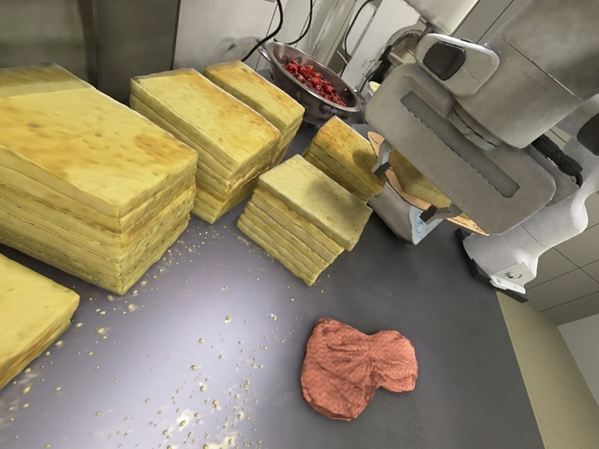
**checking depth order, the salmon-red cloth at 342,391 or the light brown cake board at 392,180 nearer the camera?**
The salmon-red cloth is the nearer one.

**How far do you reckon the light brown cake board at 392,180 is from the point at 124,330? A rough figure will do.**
The distance is about 34 cm.

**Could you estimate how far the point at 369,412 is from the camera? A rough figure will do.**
Estimated at 30 cm.

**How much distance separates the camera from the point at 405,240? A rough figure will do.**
53 cm.

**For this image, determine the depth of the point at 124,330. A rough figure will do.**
Close to 25 cm.

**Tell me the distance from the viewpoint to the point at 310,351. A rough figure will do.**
31 cm or so.

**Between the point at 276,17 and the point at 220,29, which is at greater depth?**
The point at 276,17 is further.

